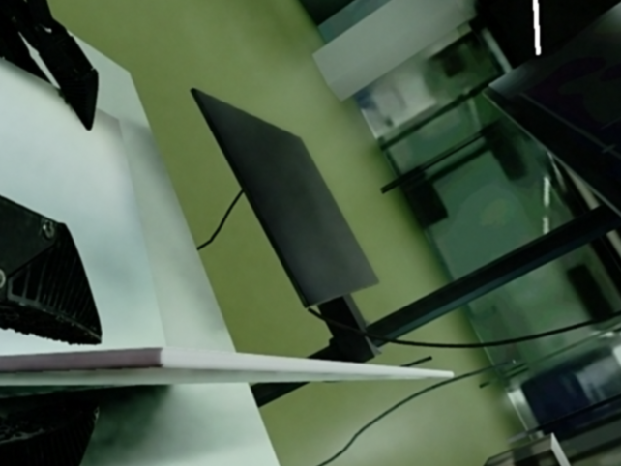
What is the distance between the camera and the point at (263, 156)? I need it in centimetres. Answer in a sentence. Measured from the camera, the point at (263, 156) is 78.2 centimetres away.
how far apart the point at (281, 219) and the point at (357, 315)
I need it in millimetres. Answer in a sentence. The actual distance between the point at (281, 219) and the point at (357, 315) is close to 185 millimetres.
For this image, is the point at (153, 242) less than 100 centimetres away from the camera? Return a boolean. True
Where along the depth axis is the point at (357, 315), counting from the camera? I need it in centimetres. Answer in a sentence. From the lens, the point at (357, 315) is about 79.5 centimetres away.
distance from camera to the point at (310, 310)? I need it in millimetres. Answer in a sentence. The camera is separated from the point at (310, 310) by 638 millimetres.
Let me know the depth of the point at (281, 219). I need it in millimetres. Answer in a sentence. The distance from the camera to the point at (281, 219) is 711 millimetres.
